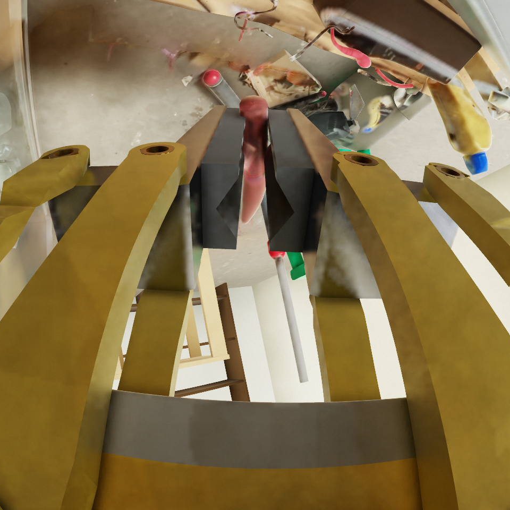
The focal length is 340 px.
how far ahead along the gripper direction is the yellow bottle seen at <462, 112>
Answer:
The axial distance from the jaws to the yellow bottle seen at <462, 112> is 225 mm.
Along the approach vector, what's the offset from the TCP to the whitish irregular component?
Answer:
Along the gripper's pointing direction, the whitish irregular component lies ahead of the fingertips by 200 mm.
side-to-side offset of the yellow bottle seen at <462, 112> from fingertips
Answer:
The side-to-side move that centers the gripper on the yellow bottle seen at <462, 112> is 234 mm right.
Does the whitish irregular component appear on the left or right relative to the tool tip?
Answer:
Measured against the claw, the whitish irregular component lies right.
